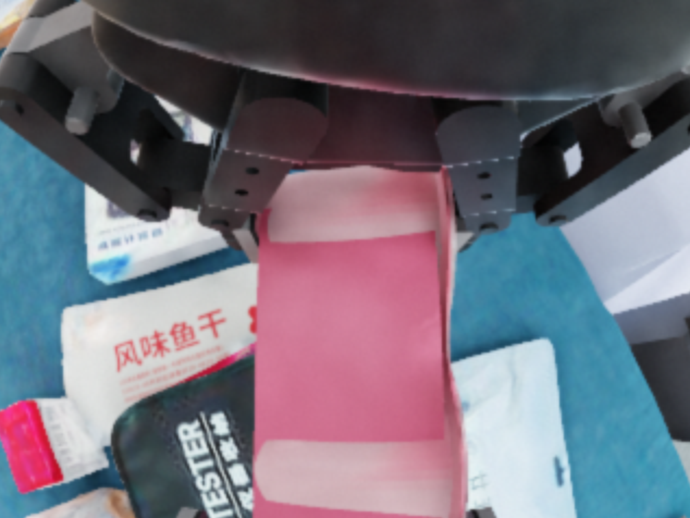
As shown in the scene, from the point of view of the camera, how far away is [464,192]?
0.077 meters

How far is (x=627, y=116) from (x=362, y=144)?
5.2 cm

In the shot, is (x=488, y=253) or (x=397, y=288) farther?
(x=488, y=253)

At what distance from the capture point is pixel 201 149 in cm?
10.2

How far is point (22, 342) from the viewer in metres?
0.307

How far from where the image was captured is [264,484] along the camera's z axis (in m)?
0.099

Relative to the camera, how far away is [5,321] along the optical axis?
1.019ft

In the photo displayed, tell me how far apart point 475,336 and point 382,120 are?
0.290m

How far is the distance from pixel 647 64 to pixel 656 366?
1.689 ft

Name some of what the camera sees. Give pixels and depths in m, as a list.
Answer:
- red-lidded white box (42, 440): 0.225 m

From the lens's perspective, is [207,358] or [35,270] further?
[35,270]

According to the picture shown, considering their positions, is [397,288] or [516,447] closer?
[397,288]

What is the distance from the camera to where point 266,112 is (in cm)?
5.0

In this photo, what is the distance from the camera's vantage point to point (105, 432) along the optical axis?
283 mm

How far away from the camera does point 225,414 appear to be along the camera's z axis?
0.801 feet

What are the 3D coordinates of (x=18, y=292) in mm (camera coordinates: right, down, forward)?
(-308, 37, 318)

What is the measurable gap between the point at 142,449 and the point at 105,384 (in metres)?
0.088

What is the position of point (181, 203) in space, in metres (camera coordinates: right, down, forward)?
(-0.043, -0.014, 0.105)
